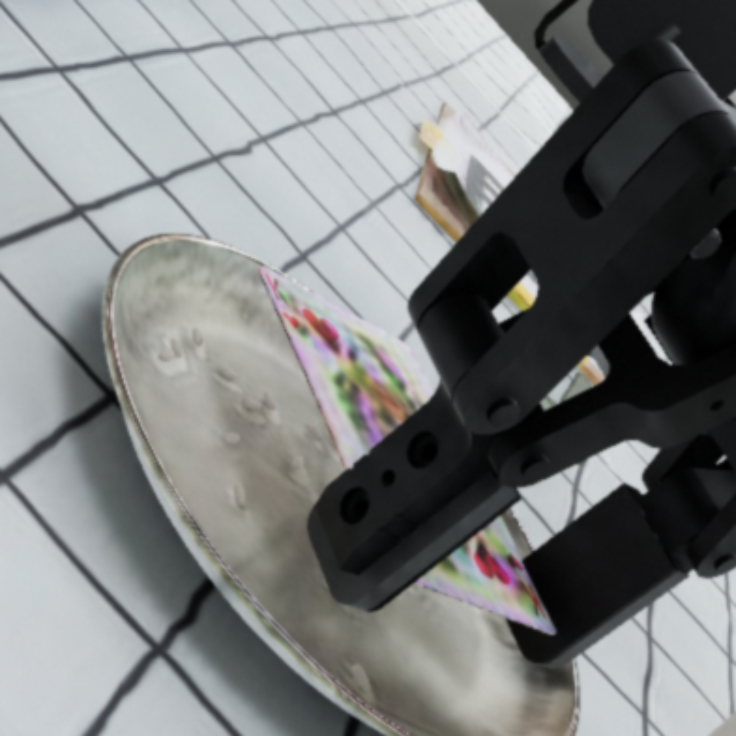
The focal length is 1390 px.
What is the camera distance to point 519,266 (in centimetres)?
21.7

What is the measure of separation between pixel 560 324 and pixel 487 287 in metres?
0.022

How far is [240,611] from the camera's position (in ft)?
0.783

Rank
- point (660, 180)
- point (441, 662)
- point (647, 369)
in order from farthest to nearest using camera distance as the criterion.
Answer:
point (441, 662) → point (647, 369) → point (660, 180)

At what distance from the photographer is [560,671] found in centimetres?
31.3

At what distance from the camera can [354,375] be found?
29.4cm

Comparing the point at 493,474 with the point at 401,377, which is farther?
the point at 401,377

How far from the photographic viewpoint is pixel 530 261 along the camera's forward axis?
0.202 meters

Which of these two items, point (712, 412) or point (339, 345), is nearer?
point (712, 412)

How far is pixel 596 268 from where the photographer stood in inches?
7.56

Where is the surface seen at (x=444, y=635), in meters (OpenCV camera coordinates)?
(0.017, 0.058, 0.303)

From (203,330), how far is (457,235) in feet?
0.794

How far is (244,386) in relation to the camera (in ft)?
1.016

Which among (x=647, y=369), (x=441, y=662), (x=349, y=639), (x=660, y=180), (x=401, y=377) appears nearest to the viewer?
(x=660, y=180)

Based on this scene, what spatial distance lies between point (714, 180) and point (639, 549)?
0.112 m

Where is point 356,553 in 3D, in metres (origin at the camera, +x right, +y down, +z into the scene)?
(-0.002, 0.031, 0.235)

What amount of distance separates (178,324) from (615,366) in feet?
0.379

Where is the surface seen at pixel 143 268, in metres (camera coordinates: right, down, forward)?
(-0.047, -0.021, 0.291)

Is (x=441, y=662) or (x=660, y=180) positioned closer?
(x=660, y=180)

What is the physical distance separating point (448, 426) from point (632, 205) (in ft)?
0.182

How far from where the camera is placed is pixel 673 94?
18.9 cm

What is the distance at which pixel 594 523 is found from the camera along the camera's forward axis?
0.287 meters

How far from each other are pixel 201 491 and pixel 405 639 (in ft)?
0.184
